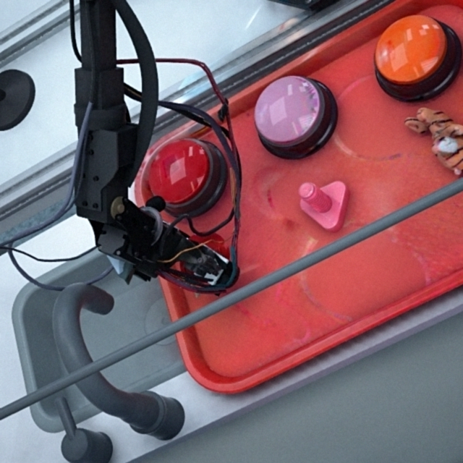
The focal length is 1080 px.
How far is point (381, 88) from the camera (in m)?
1.076
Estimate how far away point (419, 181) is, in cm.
102.5
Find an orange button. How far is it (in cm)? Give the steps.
Pixel: (426, 65)
Endpoints: (396, 100), (436, 20)
Span in the image = sqrt((436 - 396)^2 + (100 - 20)^2) = 89 px
True span: about 8.4 cm
Depth = focal length * true span / span in the image = 1080 * 8.4 / 89 = 101.9 cm
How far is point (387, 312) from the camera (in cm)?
98.3
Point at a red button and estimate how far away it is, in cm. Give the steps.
Pixel: (201, 180)
Endpoints: (167, 144), (211, 208)
Span in the image = sqrt((211 - 167)^2 + (208 - 144)^2) = 78 px
True span: about 8.3 cm
Depth = focal length * true span / span in the image = 1080 * 8.3 / 78 = 114.9 cm
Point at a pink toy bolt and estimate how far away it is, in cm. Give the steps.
Pixel: (328, 209)
Endpoints: (301, 208), (347, 206)
Span in the image = sqrt((347 - 301)^2 + (208 - 206)^2) = 46 px
True span: about 4.5 cm
Depth = focal length * true span / span in the image = 1080 * 4.5 / 46 = 105.7 cm
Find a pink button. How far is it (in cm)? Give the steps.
Pixel: (309, 105)
Endpoints: (254, 117), (337, 117)
Span in the image = 337 - 254 = 83 px
True span: about 8.4 cm
Depth = focal length * true span / span in the image = 1080 * 8.4 / 83 = 109.3 cm
